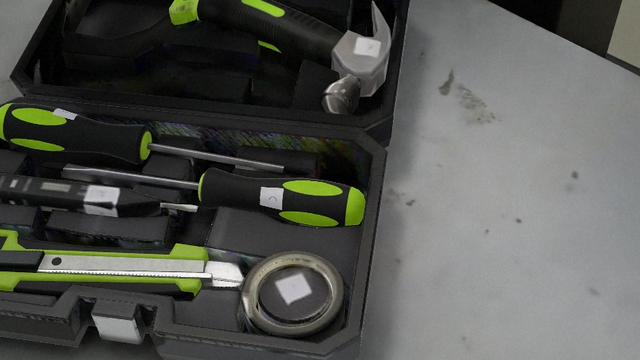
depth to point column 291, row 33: 0.590 metres
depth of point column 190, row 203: 0.526 metres
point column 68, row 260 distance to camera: 0.479 metres
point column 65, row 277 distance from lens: 0.471 metres
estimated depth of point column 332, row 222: 0.494 metres
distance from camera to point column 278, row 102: 0.582 metres
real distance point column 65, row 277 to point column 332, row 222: 0.147 metres
